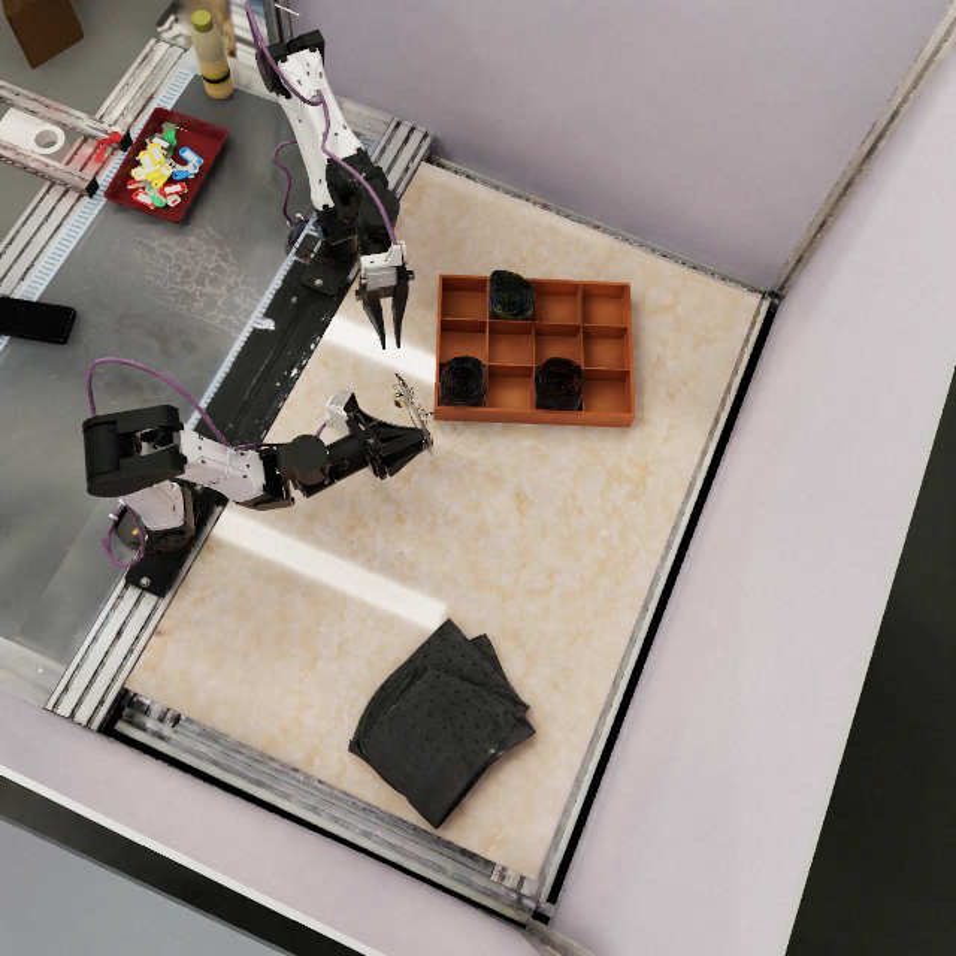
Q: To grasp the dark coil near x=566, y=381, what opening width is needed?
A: 0.3 ft.
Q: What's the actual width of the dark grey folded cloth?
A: 0.8 ft.
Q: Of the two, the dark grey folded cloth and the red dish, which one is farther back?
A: The red dish.
